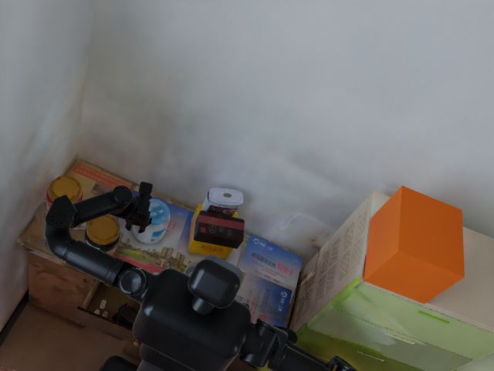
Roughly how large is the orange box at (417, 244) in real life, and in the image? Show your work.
Actual span ≈ 33.5 cm
Endpoints: (399, 294), (435, 199)
Span in pixels = √((435 − 399)² + (294 − 199)²) = 102 px
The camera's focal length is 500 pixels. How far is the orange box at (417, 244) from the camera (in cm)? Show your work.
Depth = focal length × actual span ÷ span in pixels = 500 × 33.5 ÷ 102 = 164.2 cm
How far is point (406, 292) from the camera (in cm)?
165.1
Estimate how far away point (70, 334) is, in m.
2.549
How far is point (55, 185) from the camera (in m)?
1.973
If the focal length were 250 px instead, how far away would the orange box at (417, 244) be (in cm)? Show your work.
Depth = focal length × actual span ÷ span in pixels = 250 × 33.5 ÷ 102 = 82.1 cm
